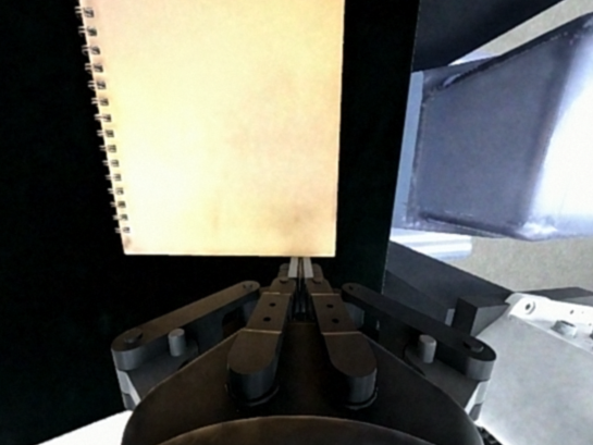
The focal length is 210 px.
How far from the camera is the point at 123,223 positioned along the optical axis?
0.466 feet

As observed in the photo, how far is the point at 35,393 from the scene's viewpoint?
157 mm

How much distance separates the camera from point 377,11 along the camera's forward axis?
0.541 ft

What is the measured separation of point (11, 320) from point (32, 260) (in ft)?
0.16

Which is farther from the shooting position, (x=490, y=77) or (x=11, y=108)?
(x=490, y=77)

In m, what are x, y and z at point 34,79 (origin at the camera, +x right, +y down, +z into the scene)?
(-0.151, -0.081, 0.129)

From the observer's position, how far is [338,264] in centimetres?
19.6

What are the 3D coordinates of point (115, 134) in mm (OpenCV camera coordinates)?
(-109, -52, 133)

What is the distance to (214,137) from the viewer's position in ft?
0.45

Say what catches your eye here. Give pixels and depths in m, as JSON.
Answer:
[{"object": "brown spiral notebook", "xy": [261, 90], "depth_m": 0.133}]

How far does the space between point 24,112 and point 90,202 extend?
0.190 feet

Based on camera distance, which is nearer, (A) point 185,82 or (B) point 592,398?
(A) point 185,82

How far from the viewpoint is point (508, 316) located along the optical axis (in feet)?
0.74

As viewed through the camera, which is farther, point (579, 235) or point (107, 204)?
point (579, 235)

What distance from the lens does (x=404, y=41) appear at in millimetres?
173

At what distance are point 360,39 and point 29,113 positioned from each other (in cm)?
21.9

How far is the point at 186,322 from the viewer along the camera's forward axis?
7.7 cm

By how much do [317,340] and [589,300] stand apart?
1.355ft
